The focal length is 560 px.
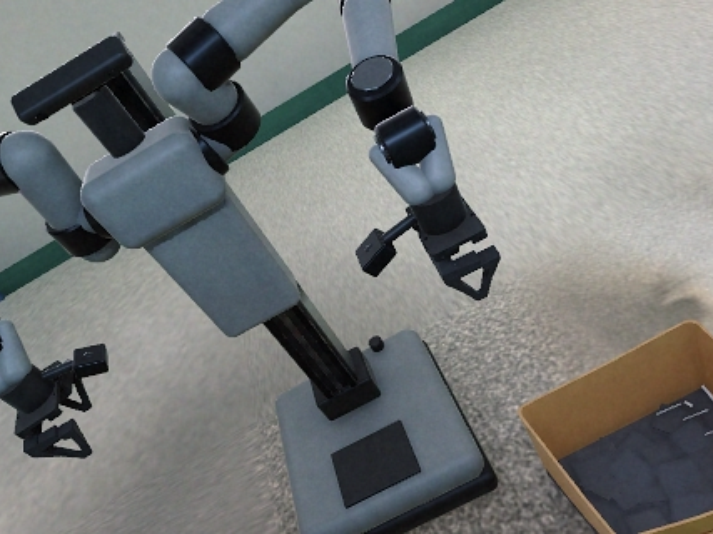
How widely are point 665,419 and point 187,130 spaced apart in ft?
3.921

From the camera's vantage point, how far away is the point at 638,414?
1.344 m

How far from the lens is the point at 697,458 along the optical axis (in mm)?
1217

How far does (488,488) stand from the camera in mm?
1318

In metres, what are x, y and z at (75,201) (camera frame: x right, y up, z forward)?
(-0.432, 0.101, 0.838)

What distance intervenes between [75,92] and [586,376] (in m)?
1.095

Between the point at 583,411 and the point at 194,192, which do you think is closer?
the point at 194,192

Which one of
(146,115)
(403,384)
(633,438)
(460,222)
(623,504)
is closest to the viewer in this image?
(460,222)

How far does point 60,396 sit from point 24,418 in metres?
0.051

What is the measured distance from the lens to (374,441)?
4.532 ft

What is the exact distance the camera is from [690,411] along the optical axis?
128.7cm

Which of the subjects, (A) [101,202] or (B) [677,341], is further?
(B) [677,341]

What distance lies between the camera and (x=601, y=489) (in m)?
1.249

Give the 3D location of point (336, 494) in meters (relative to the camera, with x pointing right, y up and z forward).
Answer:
(-0.048, -0.546, 1.333)

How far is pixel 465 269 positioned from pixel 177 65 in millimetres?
459

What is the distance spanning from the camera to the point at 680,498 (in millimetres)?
1177

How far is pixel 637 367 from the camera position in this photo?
48.80 inches

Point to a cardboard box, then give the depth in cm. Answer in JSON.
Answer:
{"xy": [695, 359], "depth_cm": 126.9}
